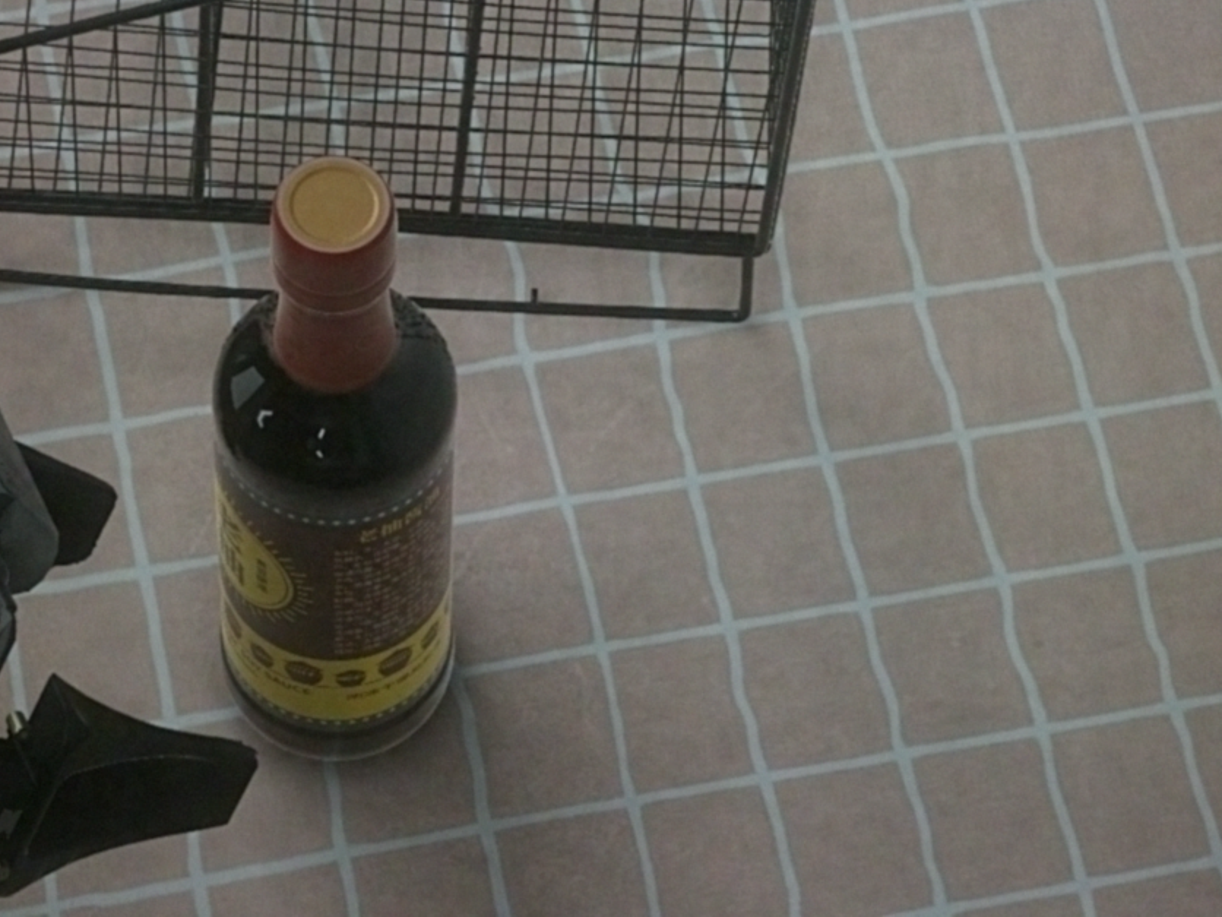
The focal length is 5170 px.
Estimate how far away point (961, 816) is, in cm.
138.8
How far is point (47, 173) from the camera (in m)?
1.478
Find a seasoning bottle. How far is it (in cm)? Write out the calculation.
Location: (298, 421)
Opposite edges: (216, 522), (454, 525)
Size in pixels = √((454 - 216)² + (525 - 522)²) = 238 px
Physical size ≈ 6.0 cm
Depth = focal length · physical size / size in pixels = 5170 · 6.0 / 238 = 130.3 cm
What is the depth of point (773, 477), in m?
1.439
